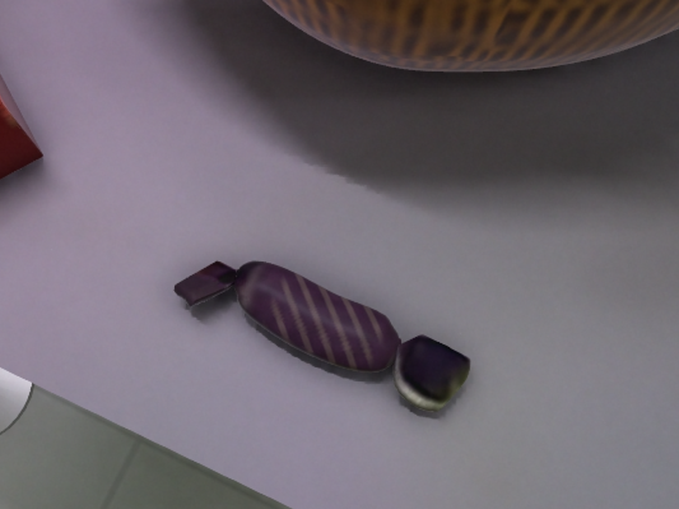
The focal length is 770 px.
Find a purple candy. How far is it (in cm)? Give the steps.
Pixel: (317, 310)
Endpoints: (201, 270), (460, 387)
Span in the image = √((460 − 201)² + (387 − 270)²) = 284 px
Real span ≈ 8.2 cm
Distance from the camera = focal length × real span ÷ span in the image = 770 × 8.2 ÷ 284 = 22.2 cm
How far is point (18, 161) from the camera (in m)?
0.245
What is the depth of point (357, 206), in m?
0.241
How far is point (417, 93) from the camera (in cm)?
25.2
